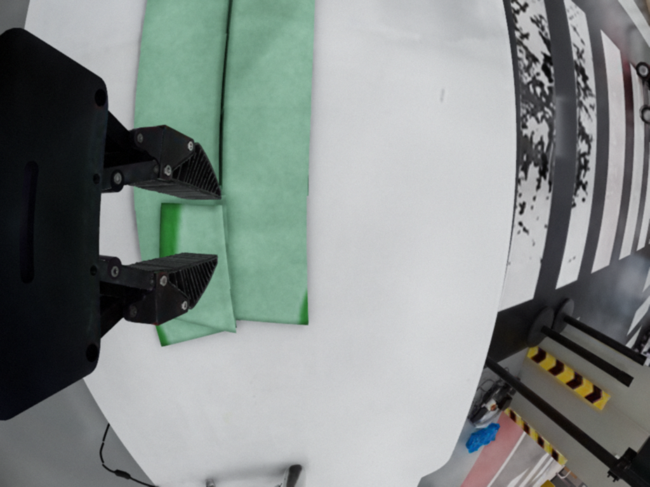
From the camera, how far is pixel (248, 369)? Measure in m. 0.318 metres
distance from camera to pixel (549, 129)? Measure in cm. 135.6 centimetres
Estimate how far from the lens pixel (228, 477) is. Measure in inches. 14.3 inches
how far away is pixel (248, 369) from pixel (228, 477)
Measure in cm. 24.5 centimetres
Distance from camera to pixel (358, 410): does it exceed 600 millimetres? No
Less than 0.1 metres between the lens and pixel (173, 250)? No
